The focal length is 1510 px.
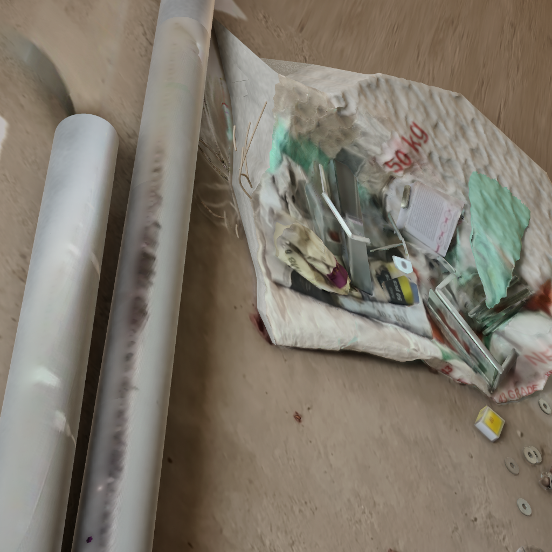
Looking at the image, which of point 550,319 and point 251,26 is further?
point 251,26

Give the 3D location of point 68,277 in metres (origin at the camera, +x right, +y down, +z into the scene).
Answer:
(-0.218, 0.002, 1.592)

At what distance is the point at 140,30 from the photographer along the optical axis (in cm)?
212.9

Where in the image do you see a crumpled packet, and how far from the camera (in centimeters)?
[293, 239], 198.6 centimeters

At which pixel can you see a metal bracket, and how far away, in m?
[467,344], 2.172 m

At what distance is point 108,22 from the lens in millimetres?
2086

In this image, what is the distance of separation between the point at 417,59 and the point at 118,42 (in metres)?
0.783

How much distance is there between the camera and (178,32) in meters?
2.060

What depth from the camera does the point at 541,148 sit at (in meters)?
2.835

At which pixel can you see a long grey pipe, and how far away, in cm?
(100, 527), 144.0 cm

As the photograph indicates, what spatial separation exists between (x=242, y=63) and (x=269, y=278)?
1.264 ft

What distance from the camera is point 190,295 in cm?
184.9

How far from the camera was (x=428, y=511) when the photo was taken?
1917mm

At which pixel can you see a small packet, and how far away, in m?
[405, 289], 2.144 m

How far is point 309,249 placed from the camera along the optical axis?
198.9 cm

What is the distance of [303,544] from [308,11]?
109.3 centimetres

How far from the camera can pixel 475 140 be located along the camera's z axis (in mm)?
2363

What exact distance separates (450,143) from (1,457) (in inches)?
43.35

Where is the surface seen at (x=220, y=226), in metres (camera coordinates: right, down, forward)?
(-0.073, -0.065, 1.978)

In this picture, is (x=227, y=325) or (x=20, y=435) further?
(x=227, y=325)

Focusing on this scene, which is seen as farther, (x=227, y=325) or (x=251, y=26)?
(x=251, y=26)

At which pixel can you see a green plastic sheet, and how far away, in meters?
(503, 221), 2.276 meters
